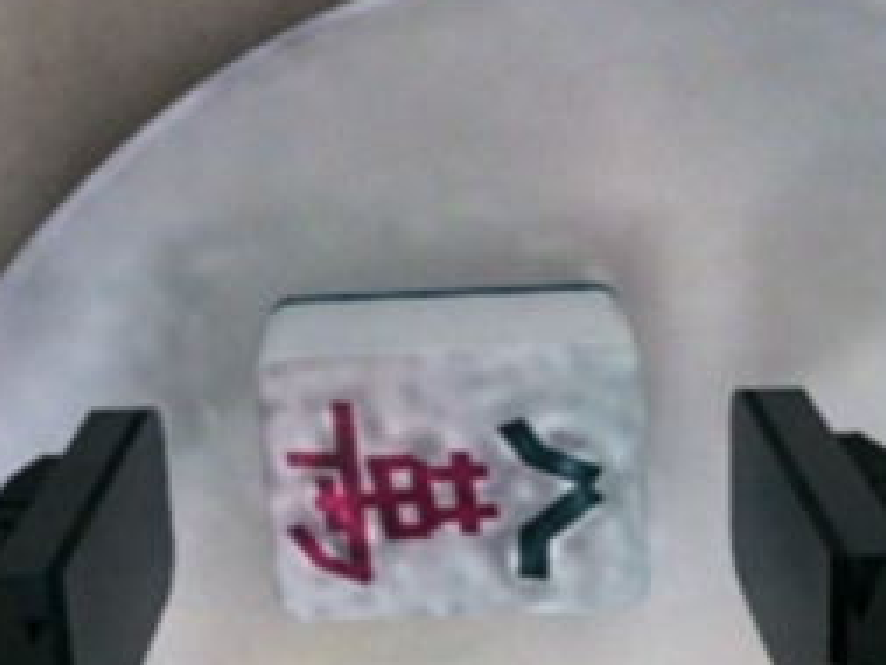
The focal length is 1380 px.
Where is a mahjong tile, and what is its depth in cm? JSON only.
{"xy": [421, 495], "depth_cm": 15.1}
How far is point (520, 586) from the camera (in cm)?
15.4
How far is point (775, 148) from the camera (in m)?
0.16
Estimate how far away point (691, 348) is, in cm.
16.7
